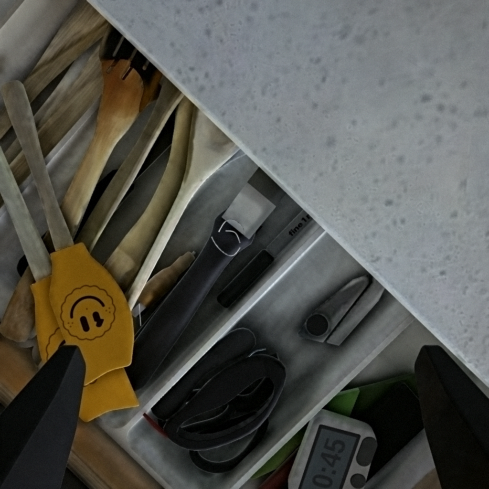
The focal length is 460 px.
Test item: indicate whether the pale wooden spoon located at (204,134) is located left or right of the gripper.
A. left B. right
A
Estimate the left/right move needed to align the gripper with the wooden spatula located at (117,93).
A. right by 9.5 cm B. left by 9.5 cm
B
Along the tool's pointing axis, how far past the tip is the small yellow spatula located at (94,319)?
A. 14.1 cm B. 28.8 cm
A
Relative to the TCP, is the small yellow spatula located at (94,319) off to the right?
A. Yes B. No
B
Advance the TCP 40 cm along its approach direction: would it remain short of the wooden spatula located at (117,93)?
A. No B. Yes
A
